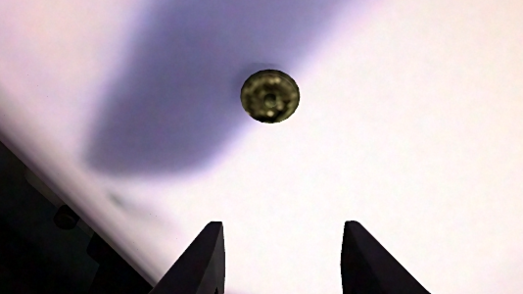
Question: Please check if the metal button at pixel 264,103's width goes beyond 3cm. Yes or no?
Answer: no

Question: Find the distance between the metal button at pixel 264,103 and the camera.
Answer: Somewhere near 14.2cm.

